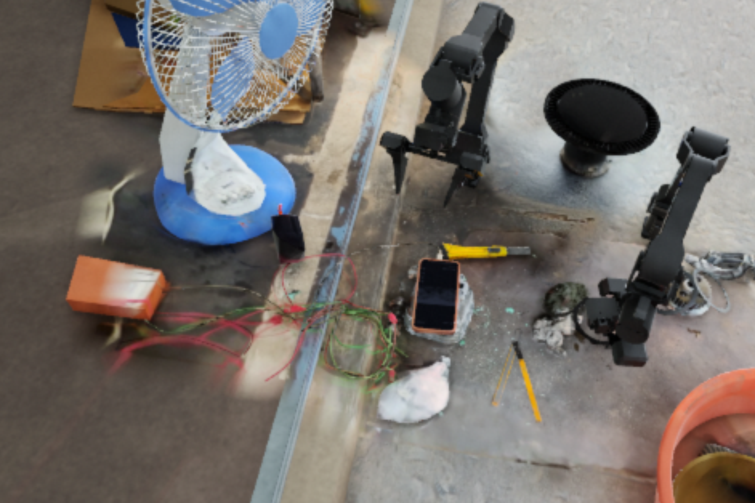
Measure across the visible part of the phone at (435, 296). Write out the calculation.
Actual size ≈ 8.1 cm
Edges: (415, 295), (458, 298)
Size in the image = √((458 - 415)² + (298 - 295)²) = 43 px
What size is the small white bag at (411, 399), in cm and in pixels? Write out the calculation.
Actual size ≈ 15.0 cm
Edges: (378, 418), (448, 379)
Size in the image = √((448 - 378)² + (418 - 379)²) = 80 px
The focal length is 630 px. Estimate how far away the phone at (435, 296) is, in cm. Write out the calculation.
Distance from the camera = focal length · actual size / size in the image = 630 · 8.1 / 43 = 118.7 cm
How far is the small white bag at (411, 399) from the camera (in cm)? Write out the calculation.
Distance from the camera = focal length · actual size / size in the image = 630 · 15.0 / 80 = 118.1 cm
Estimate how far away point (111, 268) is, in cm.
113.4
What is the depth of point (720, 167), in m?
1.101
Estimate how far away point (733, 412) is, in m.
1.160
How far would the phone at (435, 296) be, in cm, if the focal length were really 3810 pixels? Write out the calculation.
Distance from the camera = focal length · actual size / size in the image = 3810 · 8.1 / 43 = 717.7 cm
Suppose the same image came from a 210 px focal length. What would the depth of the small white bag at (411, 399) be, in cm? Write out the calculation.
Distance from the camera = focal length · actual size / size in the image = 210 · 15.0 / 80 = 39.4 cm
